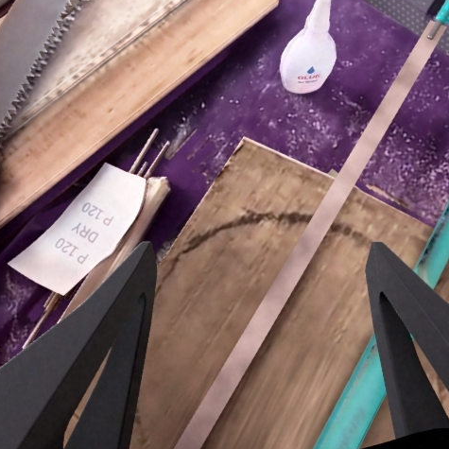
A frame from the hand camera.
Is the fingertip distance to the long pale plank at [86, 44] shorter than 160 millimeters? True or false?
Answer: False.
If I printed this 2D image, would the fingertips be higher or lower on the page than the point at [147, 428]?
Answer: The fingertips are higher in the 2D image.
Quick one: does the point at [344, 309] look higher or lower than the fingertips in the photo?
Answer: The point at [344, 309] is lower in the photo.
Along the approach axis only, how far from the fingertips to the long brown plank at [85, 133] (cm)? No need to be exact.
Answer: Approx. 20 centimeters.
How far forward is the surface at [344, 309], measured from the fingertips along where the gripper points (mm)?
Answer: Around 62 millimeters to go.
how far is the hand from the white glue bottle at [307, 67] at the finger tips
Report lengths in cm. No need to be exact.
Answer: The gap is 23 centimeters.
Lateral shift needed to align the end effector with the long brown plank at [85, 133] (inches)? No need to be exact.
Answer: 6 inches left to line up with the long brown plank at [85, 133].
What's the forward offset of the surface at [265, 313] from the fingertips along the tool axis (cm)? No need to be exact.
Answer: Roughly 6 centimeters ahead of the tips.
